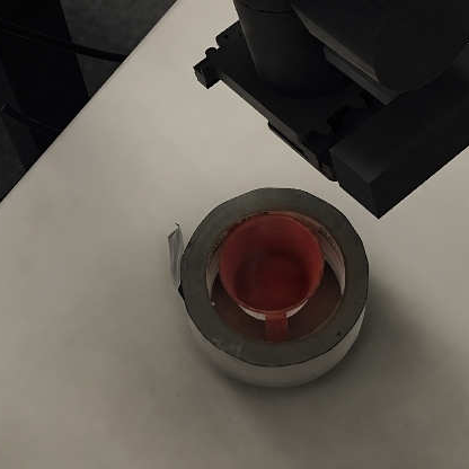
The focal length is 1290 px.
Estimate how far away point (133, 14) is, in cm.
164.2
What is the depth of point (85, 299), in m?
0.74
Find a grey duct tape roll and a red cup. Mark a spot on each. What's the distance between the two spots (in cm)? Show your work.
Grey duct tape roll: pixel (238, 356), depth ≈ 68.3 cm
Red cup: pixel (289, 268), depth ≈ 75.1 cm
Offset across the image ≈ 5.0 cm
Depth offset = 75.1 - 68.3 = 6.8 cm
Total distance = sqrt(offset across the image^2 + depth offset^2) = sqrt(5.0^2 + 6.8^2) = 8.4 cm
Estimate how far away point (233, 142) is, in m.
0.78
